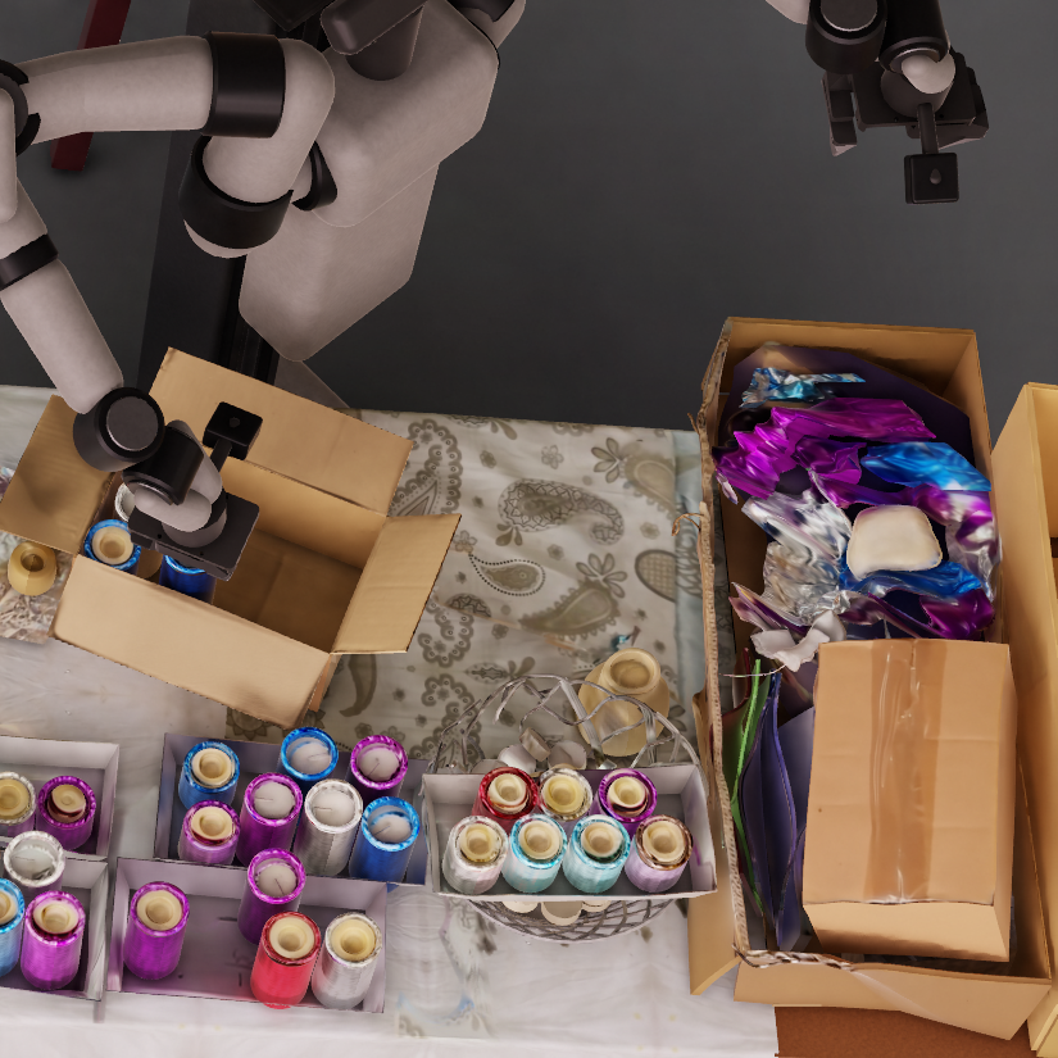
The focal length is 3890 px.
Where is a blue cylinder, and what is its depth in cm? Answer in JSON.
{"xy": [389, 841], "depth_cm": 345.3}
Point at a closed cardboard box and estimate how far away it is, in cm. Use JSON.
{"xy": [871, 853], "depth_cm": 339.6}
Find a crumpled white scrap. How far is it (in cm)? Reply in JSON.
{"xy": [794, 654], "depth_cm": 354.5}
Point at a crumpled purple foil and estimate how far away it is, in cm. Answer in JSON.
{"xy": [770, 457], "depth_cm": 365.6}
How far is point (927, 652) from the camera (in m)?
3.46
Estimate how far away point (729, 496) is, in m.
3.60
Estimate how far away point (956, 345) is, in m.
3.75
